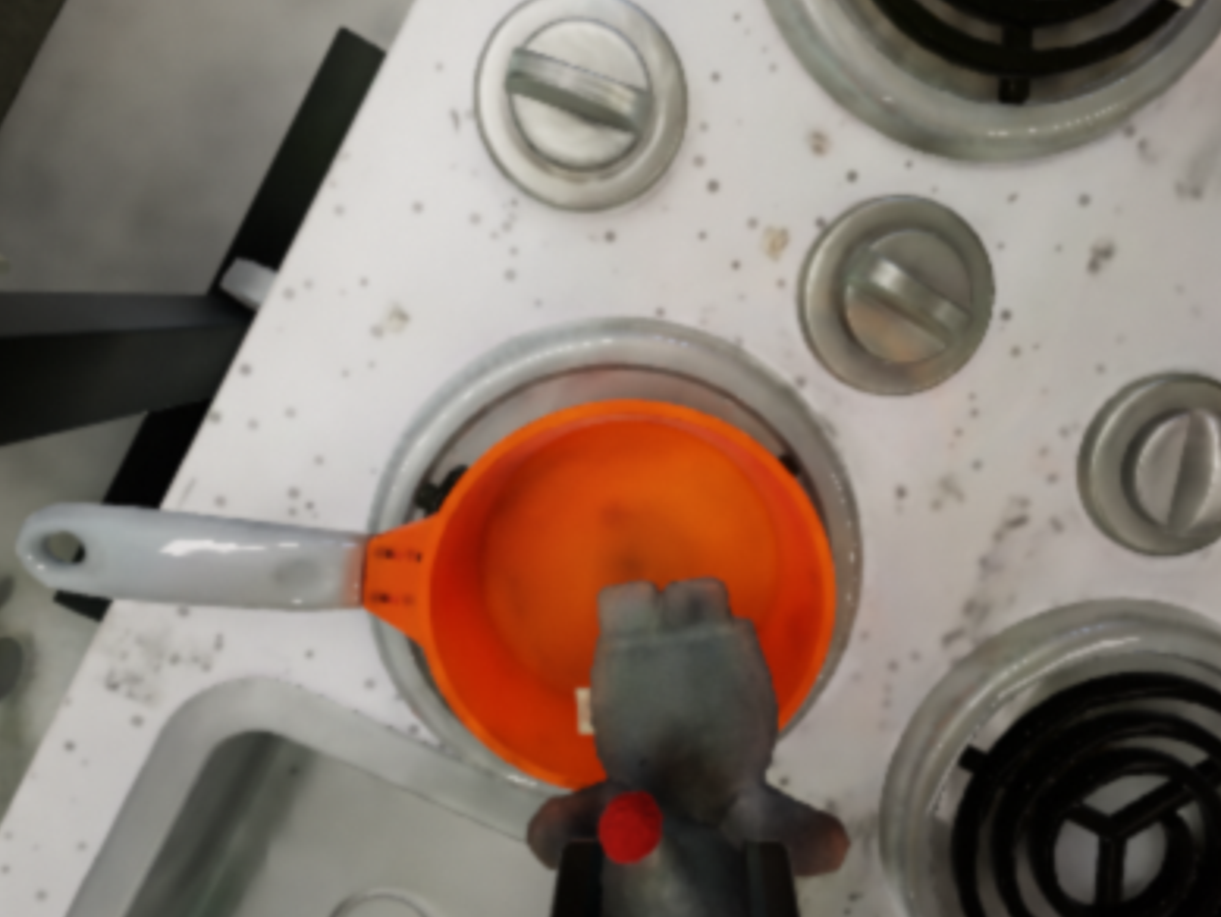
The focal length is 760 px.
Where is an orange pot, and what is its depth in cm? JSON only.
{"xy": [459, 566], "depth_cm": 17.2}
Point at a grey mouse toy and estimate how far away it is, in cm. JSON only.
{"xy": [660, 673], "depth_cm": 12.7}
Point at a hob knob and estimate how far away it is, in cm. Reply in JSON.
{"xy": [1203, 488], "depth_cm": 19.9}
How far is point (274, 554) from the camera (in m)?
0.151
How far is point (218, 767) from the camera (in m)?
0.219
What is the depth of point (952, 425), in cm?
21.1
